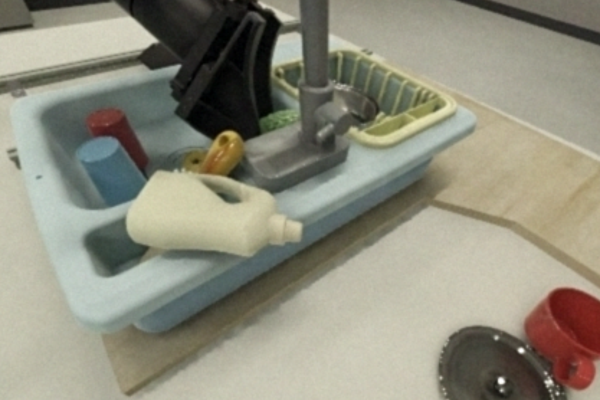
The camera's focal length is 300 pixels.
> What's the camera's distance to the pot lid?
Looks like 23.7 centimeters.
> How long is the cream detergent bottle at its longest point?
About 9.2 centimeters, I think.
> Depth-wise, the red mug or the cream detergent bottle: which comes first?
The cream detergent bottle.
